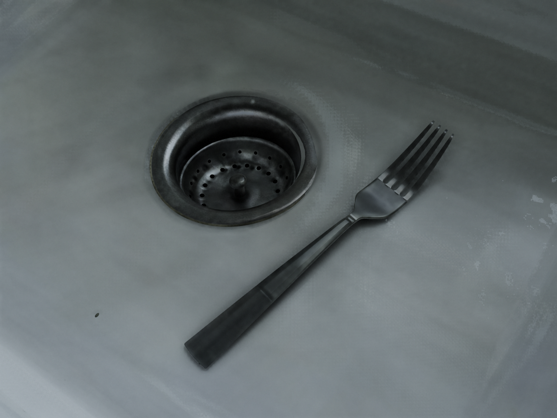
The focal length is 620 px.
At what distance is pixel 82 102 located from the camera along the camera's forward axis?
0.45m

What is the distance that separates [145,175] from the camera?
0.41 m

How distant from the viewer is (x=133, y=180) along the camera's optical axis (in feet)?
1.33

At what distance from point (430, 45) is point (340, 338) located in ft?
0.73

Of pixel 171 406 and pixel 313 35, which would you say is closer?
pixel 171 406

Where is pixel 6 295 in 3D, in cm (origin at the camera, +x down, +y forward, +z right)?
(5.0, 35.5, -15.7)

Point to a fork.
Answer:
[233,318]

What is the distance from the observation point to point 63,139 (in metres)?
0.43

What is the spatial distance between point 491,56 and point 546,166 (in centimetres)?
8.6

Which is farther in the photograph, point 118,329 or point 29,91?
point 29,91

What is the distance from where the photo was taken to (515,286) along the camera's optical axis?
0.34m

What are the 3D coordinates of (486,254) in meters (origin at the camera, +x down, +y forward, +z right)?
(0.026, 0.355, 0.120)

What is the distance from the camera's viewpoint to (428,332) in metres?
0.33

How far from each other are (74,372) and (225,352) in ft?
0.26

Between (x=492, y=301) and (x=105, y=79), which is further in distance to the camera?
(x=105, y=79)

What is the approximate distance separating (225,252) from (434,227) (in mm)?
126

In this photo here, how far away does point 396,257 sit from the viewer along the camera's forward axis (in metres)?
0.36

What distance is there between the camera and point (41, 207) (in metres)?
0.40
